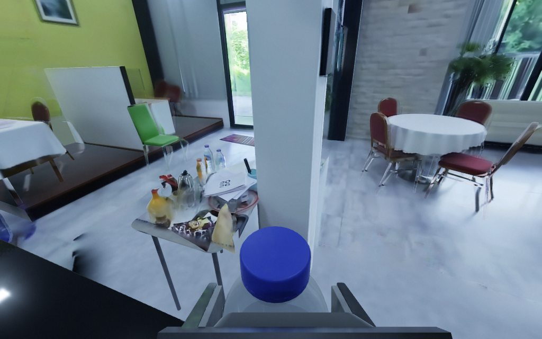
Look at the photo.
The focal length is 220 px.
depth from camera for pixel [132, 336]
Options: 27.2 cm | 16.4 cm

27.2 cm

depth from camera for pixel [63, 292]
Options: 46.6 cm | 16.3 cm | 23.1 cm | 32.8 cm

32.8 cm

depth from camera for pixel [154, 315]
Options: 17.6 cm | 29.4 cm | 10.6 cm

29.4 cm

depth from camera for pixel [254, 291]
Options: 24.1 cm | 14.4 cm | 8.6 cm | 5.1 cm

8.6 cm

